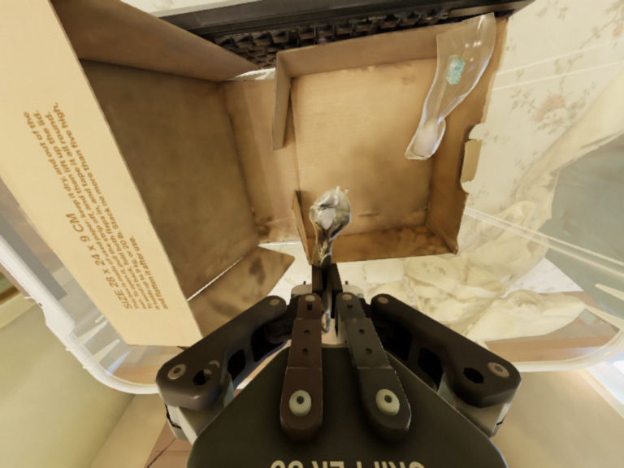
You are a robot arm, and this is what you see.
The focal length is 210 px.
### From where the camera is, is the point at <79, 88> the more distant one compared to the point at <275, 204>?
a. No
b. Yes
a.

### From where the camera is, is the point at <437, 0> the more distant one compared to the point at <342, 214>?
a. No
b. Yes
b.

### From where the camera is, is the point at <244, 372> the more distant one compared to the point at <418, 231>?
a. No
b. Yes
a.

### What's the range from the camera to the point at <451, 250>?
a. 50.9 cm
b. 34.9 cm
b.

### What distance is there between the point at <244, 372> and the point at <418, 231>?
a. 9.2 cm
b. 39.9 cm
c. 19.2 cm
b.

